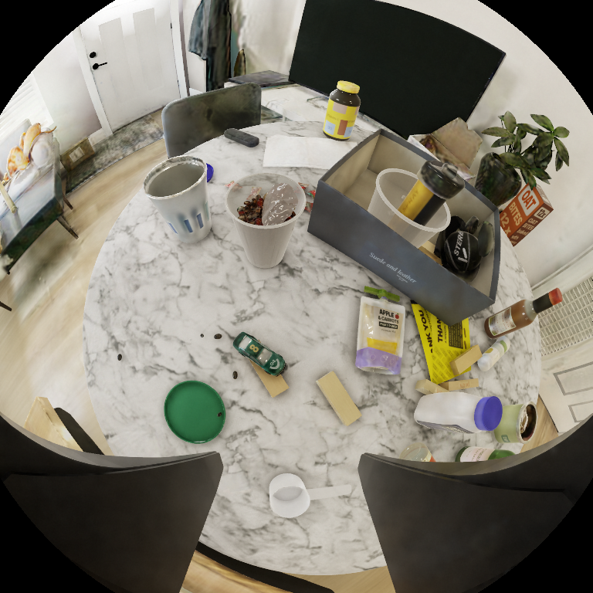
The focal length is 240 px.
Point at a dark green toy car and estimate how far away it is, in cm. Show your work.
Pixel: (249, 345)
Edges: (235, 337), (283, 370)
Span in pixels = √((283 − 235)² + (370 − 337)²) = 58 px
Real span ≈ 7.3 cm
Depth = focal length × real span / span in pixels = 240 × 7.3 / 58 = 30.2 cm
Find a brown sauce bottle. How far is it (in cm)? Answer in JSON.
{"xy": [512, 316], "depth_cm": 30.2}
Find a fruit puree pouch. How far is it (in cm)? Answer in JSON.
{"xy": [387, 322], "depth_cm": 32.8}
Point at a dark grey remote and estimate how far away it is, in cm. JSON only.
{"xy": [230, 135], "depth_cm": 48.8}
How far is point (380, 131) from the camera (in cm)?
40.0
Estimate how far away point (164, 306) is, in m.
0.325
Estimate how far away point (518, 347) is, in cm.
36.9
